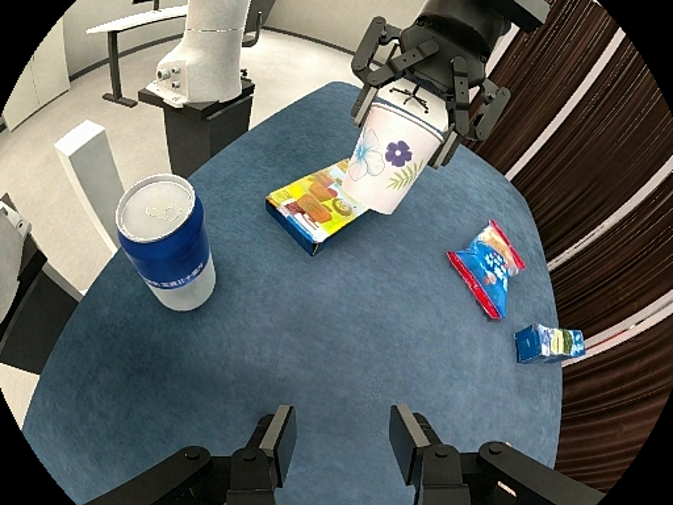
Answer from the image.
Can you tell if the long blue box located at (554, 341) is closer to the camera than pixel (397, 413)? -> No.
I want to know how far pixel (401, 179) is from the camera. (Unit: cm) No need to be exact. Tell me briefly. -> Depth: 19 cm.
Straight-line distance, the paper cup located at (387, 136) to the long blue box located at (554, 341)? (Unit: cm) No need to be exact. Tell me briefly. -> 41 cm
